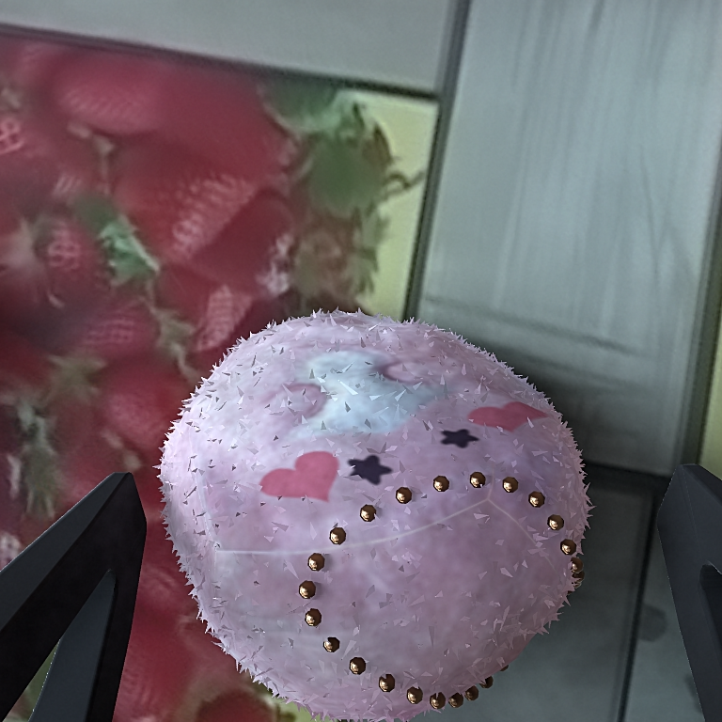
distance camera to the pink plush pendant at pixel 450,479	95 mm
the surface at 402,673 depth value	92 mm
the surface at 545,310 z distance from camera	142 mm
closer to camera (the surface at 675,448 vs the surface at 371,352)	the surface at 371,352
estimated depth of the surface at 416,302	144 mm
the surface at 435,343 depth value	115 mm
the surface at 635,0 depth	143 mm
